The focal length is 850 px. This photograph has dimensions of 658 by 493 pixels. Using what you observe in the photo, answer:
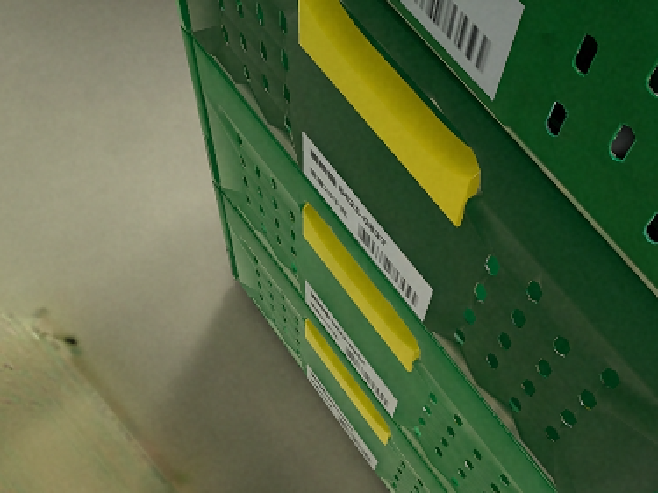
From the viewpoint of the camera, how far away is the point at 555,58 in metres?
0.237

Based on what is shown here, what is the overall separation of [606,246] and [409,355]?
0.254 meters

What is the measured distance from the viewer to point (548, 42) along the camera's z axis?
236 millimetres

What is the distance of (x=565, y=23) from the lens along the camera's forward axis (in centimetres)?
22.5

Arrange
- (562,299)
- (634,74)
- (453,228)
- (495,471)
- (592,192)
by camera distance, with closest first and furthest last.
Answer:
(634,74) → (592,192) → (562,299) → (453,228) → (495,471)

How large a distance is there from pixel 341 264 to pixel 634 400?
25.0cm

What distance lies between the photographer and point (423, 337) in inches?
18.54

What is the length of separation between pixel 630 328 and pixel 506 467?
0.212m

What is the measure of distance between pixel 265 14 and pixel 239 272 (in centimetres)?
47.8

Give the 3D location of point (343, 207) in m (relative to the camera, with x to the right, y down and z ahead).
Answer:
(0.008, -0.021, 0.468)

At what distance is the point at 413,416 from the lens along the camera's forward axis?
595 millimetres

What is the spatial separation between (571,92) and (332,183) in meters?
0.232

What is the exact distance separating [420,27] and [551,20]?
0.068 meters

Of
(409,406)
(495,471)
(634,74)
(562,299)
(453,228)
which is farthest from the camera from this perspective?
(409,406)

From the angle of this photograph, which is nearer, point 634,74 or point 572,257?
point 634,74

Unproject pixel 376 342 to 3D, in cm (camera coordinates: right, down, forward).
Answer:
(3.2, 6.5, 56.5)

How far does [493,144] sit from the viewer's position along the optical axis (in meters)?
0.293

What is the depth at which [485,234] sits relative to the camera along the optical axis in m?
0.343

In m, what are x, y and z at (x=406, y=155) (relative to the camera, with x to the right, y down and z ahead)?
(0.033, -0.039, 0.358)

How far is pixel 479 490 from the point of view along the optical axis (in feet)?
1.809

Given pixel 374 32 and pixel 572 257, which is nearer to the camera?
pixel 572 257

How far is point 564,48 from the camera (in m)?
0.232

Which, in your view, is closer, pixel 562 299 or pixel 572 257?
pixel 572 257
